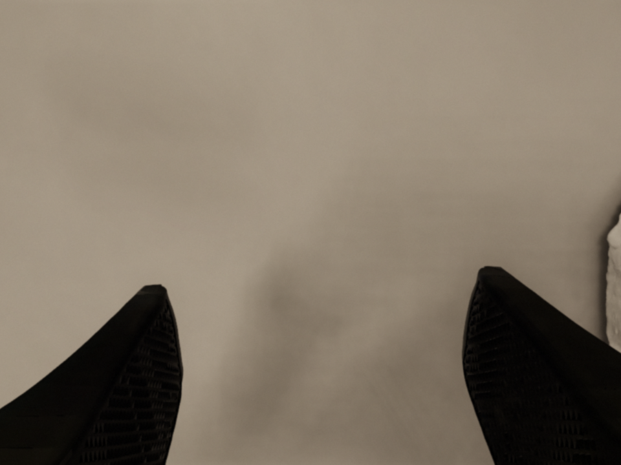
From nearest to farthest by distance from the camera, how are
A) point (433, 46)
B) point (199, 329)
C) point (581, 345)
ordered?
point (581, 345), point (433, 46), point (199, 329)

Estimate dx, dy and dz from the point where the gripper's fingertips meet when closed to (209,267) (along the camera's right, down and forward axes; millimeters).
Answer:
(-32, -6, 65)

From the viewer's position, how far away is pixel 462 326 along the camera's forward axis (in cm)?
18.7

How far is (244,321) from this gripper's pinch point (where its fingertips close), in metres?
0.07

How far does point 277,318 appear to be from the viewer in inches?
7.44

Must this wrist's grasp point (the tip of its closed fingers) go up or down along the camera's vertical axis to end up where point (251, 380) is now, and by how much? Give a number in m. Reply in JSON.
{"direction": "down", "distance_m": 0.030}

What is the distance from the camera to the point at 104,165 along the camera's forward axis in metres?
0.18

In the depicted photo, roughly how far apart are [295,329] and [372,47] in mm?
85

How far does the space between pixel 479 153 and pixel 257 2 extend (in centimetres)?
7.3

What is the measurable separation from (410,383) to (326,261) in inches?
1.82

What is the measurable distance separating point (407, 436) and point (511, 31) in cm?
12.3

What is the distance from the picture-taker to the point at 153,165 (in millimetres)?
180

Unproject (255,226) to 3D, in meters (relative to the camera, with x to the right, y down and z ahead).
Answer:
(-0.016, -0.002, 0.183)

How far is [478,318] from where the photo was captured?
0.11 metres

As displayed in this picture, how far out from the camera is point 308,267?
185mm

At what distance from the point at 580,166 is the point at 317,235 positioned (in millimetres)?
76

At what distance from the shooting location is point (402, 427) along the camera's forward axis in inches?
7.68

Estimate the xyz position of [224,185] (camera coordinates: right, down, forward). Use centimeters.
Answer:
(-2.5, -1.3, 18.1)

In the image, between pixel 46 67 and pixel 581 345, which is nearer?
pixel 581 345

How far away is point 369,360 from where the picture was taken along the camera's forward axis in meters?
0.19

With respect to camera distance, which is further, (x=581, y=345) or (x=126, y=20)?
(x=126, y=20)

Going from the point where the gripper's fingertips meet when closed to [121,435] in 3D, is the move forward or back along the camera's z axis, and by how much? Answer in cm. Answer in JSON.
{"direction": "back", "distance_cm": 3.2}

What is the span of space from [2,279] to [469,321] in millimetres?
142

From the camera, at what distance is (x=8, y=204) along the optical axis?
0.605 feet

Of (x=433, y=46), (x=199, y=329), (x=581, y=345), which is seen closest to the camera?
(x=581, y=345)

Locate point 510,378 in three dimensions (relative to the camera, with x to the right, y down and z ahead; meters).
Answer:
(0.031, 0.023, 0.098)

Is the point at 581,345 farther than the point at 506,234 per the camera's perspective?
No
